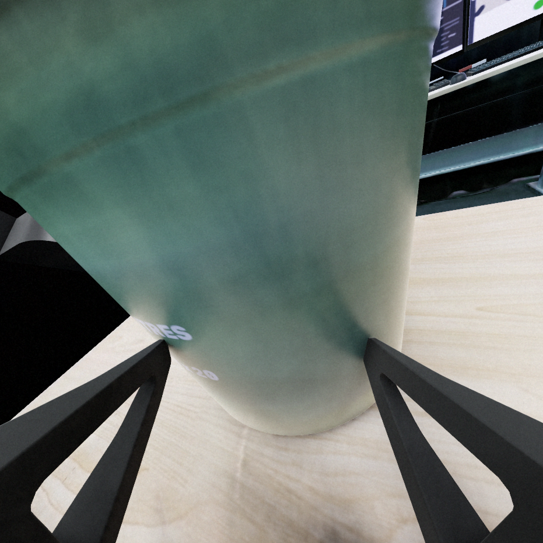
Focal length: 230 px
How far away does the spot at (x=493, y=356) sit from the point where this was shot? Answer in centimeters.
roughly 14.5 cm
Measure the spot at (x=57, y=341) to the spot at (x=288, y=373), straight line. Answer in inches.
roughly 55.2 in
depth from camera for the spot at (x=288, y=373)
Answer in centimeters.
roughly 10.0 cm
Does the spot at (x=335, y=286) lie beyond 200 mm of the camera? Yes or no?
no
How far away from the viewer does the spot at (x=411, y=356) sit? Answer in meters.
roughly 0.160 m
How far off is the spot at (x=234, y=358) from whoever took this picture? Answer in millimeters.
roughly 93 mm
